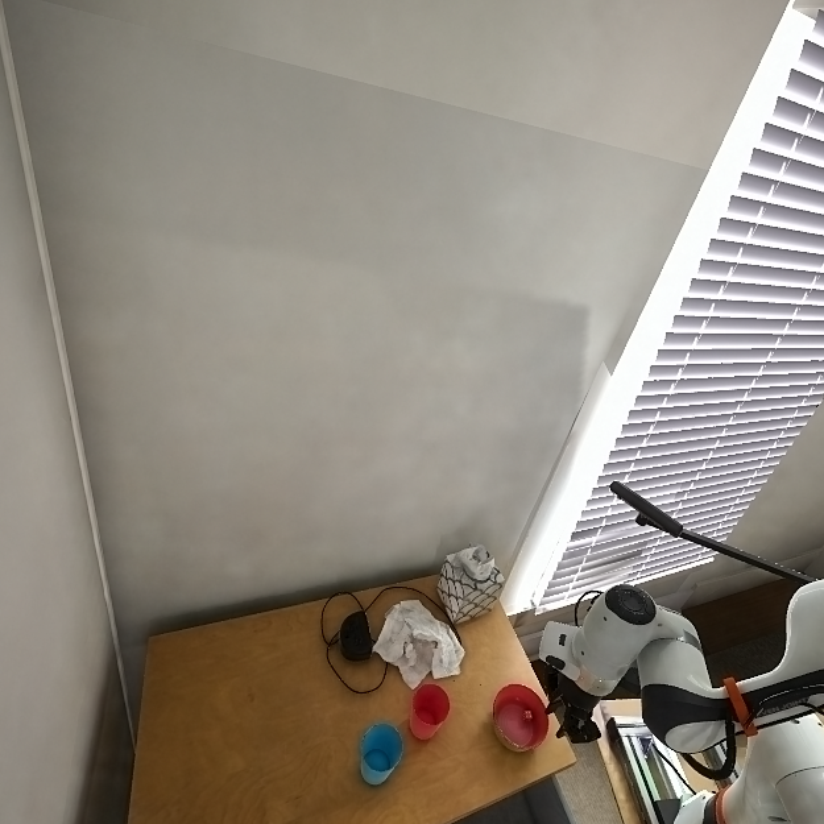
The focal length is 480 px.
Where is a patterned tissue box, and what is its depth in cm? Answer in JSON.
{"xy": [470, 596], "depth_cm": 114.8}
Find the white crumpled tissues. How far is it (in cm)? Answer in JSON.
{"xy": [419, 626], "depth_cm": 109.5}
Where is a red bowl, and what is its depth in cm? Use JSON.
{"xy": [512, 723], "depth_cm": 103.2}
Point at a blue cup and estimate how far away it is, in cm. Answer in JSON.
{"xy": [382, 754], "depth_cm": 93.6}
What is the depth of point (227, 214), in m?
0.675
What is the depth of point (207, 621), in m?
1.130
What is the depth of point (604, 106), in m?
0.783
